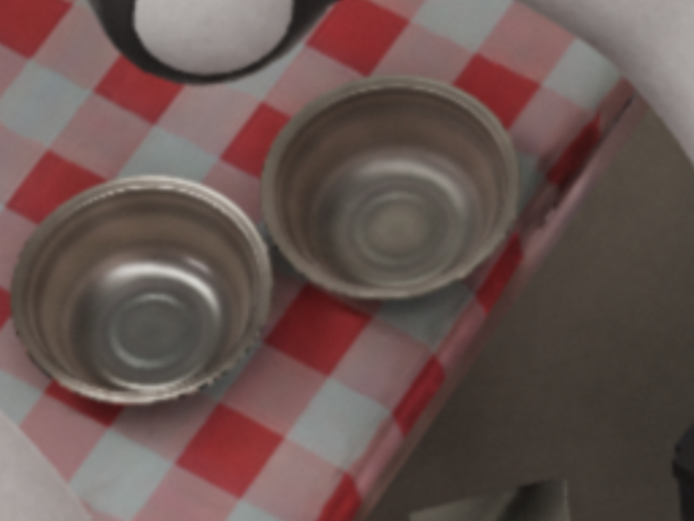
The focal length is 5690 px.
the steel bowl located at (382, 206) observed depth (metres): 2.9
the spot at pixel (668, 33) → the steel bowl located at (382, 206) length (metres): 0.5
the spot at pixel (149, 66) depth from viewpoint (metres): 2.4
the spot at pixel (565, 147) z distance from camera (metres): 3.0
